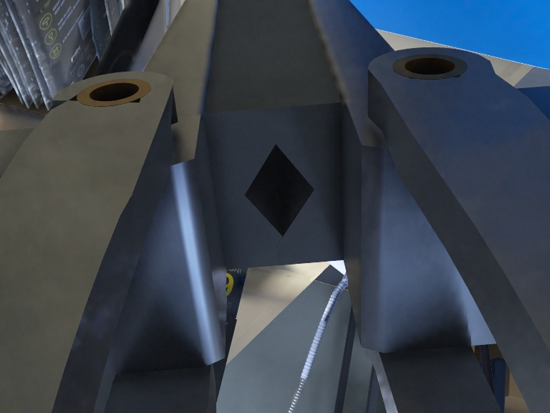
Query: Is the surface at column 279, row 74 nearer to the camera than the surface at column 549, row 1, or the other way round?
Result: surface at column 279, row 74
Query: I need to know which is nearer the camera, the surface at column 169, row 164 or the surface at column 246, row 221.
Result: surface at column 169, row 164
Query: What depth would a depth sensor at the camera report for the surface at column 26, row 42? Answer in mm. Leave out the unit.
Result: 332
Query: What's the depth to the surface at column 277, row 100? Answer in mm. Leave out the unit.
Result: 63
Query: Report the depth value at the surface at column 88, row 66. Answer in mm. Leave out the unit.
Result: 397
